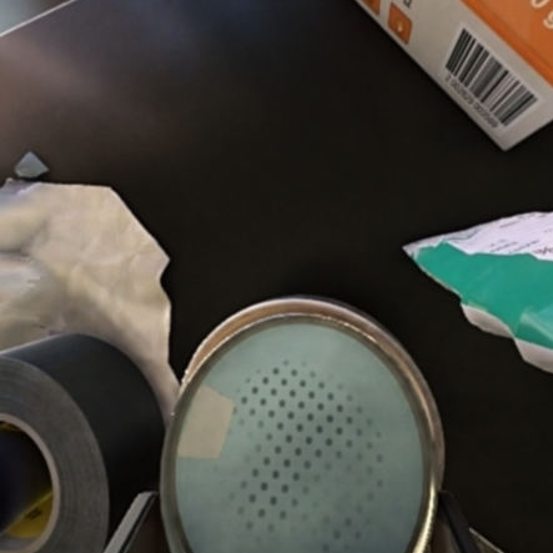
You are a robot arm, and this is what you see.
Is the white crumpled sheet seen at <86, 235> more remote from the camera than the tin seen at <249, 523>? yep
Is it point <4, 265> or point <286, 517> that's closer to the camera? point <286, 517>
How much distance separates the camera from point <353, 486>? 92 mm
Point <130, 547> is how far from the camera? 91 mm
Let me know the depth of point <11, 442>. 210 mm
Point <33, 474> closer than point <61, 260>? yep
